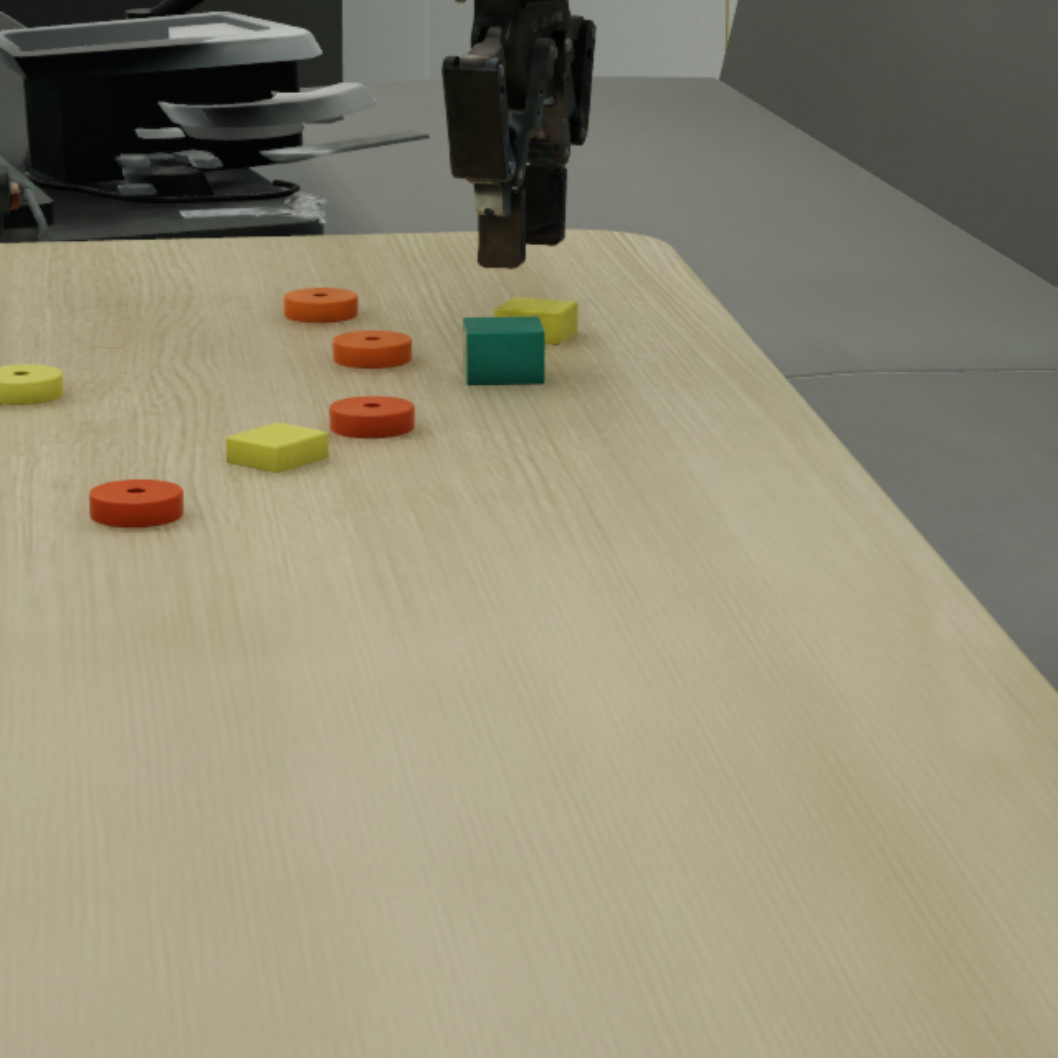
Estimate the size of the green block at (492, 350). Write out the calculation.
Actual span ~ 3.6 cm
Edges: (462, 350), (545, 350)
Apparent span = 545 - 462 = 83 px
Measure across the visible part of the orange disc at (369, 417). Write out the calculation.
Actual span ~ 3.6 cm
Edges: (329, 417), (414, 417)
Apparent span = 414 - 329 = 85 px
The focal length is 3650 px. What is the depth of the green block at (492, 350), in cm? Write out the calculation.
Depth = focal length * actual span / apparent span = 3650 * 3.6 / 83 = 158.3 cm
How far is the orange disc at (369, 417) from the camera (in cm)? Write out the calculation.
Depth = focal length * actual span / apparent span = 3650 * 3.6 / 85 = 154.6 cm
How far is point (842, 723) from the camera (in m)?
1.17
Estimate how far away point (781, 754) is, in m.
1.14
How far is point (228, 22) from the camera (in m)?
2.29
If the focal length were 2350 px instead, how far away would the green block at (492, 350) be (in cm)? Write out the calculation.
Depth = focal length * actual span / apparent span = 2350 * 3.6 / 83 = 101.9 cm
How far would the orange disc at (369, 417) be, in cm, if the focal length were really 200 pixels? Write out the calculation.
Depth = focal length * actual span / apparent span = 200 * 3.6 / 85 = 8.5 cm
